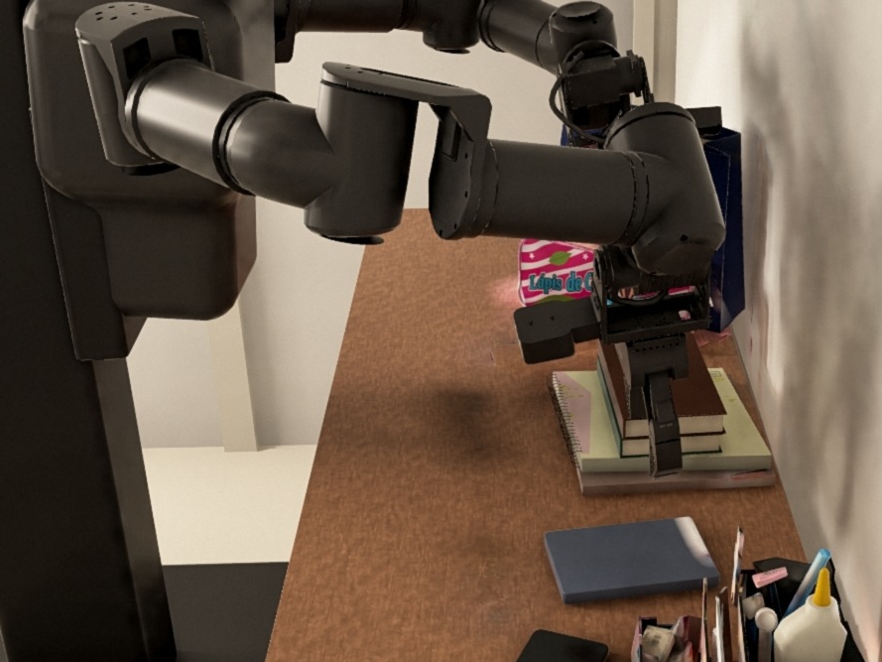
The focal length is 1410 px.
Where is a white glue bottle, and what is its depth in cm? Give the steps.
Pixel: (819, 630)
Edges: (775, 632), (843, 647)
Size in the image = √((843 - 775)² + (647 - 632)²) = 70 px
True size ≈ 5.4 cm
Depth = focal length · true size / size in the image = 1410 · 5.4 / 70 = 108.8 cm
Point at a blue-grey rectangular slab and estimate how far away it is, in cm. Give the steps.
Pixel: (634, 554)
Edges: (552, 568), (708, 551)
Size in the image = √((708 - 552)² + (568 - 551)²) = 157 px
True size ≈ 15.1 cm
Depth = focal length · true size / size in the image = 1410 · 15.1 / 157 = 135.6 cm
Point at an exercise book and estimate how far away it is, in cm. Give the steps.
Pixel: (699, 478)
Edges: (579, 481), (775, 480)
Size in the image = √((775 - 579)² + (481 - 480)²) = 196 px
True size ≈ 20.4 cm
Depth = focal length · true size / size in the image = 1410 · 20.4 / 196 = 146.8 cm
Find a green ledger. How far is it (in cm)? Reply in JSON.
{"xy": [624, 450], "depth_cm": 147.8}
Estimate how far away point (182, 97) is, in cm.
114.6
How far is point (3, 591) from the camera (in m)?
1.736
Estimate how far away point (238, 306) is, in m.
2.913
